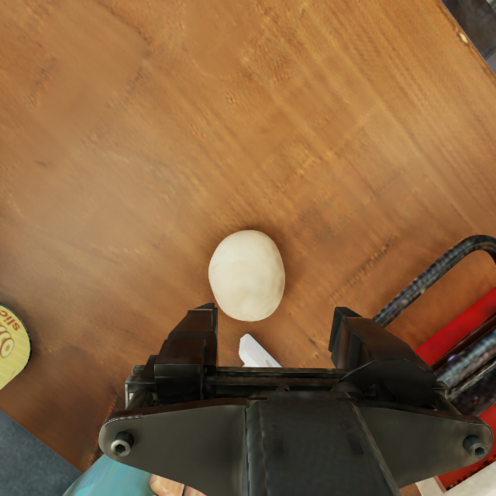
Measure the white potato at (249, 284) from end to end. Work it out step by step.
Real span ≈ 5.3 cm
Edges: (233, 233), (261, 319)
Span in pixels = √((261 − 233)² + (319 − 233)²) = 90 px
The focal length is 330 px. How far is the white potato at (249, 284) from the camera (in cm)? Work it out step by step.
Depth = focal length × real span / span in pixels = 330 × 5.3 / 90 = 19.4 cm
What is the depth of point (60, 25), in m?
0.18
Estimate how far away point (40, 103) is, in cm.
19.5
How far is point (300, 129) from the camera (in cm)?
19.8
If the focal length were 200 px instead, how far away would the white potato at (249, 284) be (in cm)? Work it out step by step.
Depth = focal length × real span / span in pixels = 200 × 5.3 / 90 = 11.8 cm
